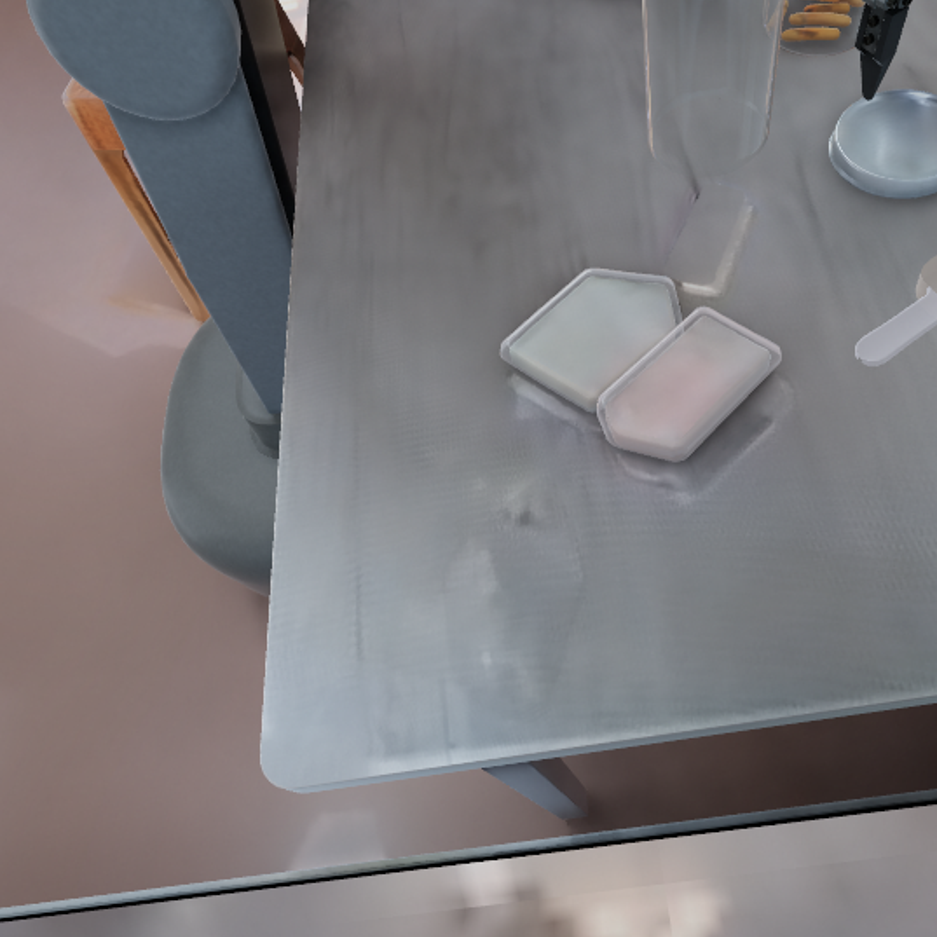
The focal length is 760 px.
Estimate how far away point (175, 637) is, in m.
1.291
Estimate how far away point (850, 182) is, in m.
0.530
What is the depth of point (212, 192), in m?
0.720
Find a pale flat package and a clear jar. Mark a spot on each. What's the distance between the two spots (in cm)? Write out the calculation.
Pale flat package: pixel (632, 311), depth ≈ 49.1 cm
Clear jar: pixel (707, 84), depth ≈ 48.8 cm
Difference across the image ≈ 15.3 cm
Depth difference = 49.1 - 48.8 = 0.3 cm
Straight-line distance = sqrt(difference across the image^2 + depth difference^2) = sqrt(15.3^2 + 0.3^2) = 15.3 cm
